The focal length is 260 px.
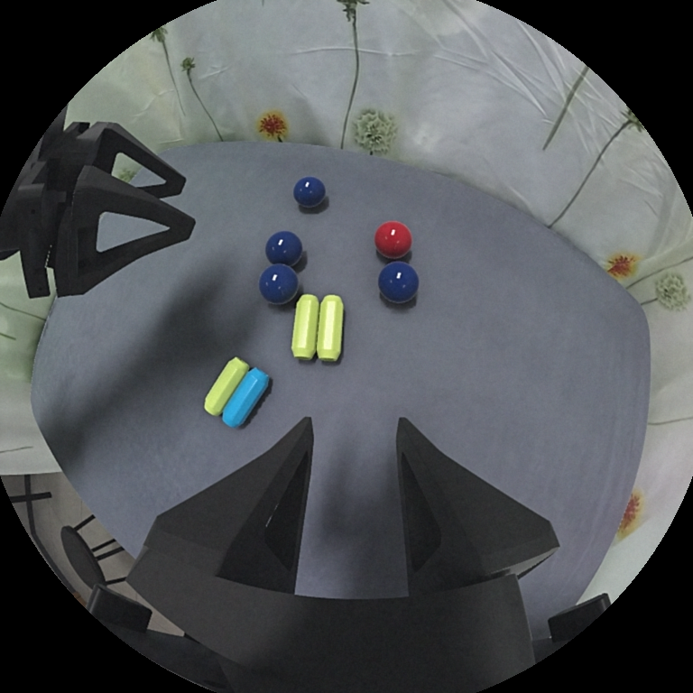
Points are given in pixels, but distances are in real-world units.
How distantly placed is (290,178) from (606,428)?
49.1 cm

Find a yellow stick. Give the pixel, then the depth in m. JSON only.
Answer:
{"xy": [305, 305], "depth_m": 0.198}

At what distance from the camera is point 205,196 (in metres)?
0.262

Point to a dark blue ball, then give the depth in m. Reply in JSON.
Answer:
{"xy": [307, 193], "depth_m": 0.218}

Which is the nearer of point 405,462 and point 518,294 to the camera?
point 405,462

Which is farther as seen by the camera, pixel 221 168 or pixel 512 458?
pixel 221 168

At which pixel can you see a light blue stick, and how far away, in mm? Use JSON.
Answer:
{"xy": [239, 407], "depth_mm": 181}

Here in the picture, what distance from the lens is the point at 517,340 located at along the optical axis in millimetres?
206

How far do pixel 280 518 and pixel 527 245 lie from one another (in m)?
0.336

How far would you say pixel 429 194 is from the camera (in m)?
0.248

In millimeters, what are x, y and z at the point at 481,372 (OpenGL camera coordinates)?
(118, -22, -200)

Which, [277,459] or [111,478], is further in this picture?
[111,478]

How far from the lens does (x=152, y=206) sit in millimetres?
86

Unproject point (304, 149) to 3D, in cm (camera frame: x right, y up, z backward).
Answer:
(-5.8, 27.2, -27.5)

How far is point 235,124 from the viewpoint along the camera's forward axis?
303mm

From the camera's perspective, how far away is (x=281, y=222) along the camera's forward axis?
242 millimetres

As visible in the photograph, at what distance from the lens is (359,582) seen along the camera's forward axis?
0.159 metres

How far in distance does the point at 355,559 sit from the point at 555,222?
17.43 inches

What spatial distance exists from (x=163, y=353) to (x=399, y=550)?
29.0cm

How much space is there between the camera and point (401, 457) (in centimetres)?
9.3
